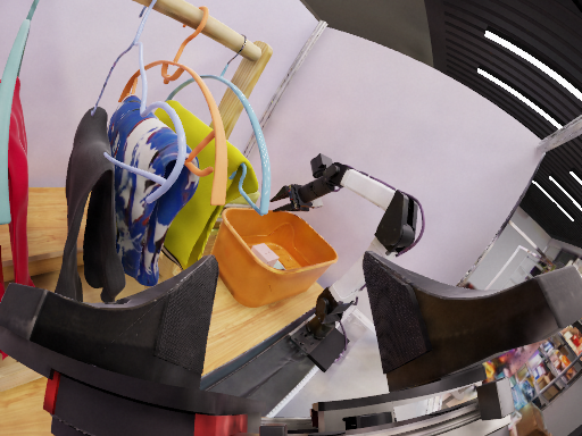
How far should you strafe to line up with the orange hanger at x=215, y=200? Answer in a sentence.
The horizontal offset in the image from the tool tip to the orange hanger at x=215, y=200 is 6.4 centimeters to the left.
hmm, the wooden clothes rack at x=257, y=61... left of my hand or right? Answer in a sentence.
The side of the gripper that the wooden clothes rack at x=257, y=61 is on is the left.
How far does the hand need to go straight ahead to be even with the light blue hanger at x=265, y=173? Answer in a sentence.
Only counting the approach direction, the light blue hanger at x=265, y=173 is forward of the fingertip plane by 14.6 centimeters.
To grab the dark grey trousers at x=82, y=175, do I steer left or right? Answer in a sentence.
To bring the tool in line with the dark grey trousers at x=82, y=175, nudge it left.
The light blue hanger at x=265, y=173 sits on which side of the fingers, left or right? Answer in a sentence.
The lateral correction needed for the light blue hanger at x=265, y=173 is to the left.
Forward gap along the gripper's pointing direction between gripper tips and the orange hanger at x=215, y=200? Answer in a sentence.
For the fingertips to be even with the orange hanger at x=215, y=200, the arm must advance 8.2 centimeters.
Teleop check — nudging the hand 5 centimeters forward, would it still be short of the dark grey trousers at x=82, y=175? Return a boolean.
True
Determine if the end effector, advanced 20 centimeters along its pointing direction, would still be short of the wooden clothes rack at x=257, y=61. Return a boolean.
True
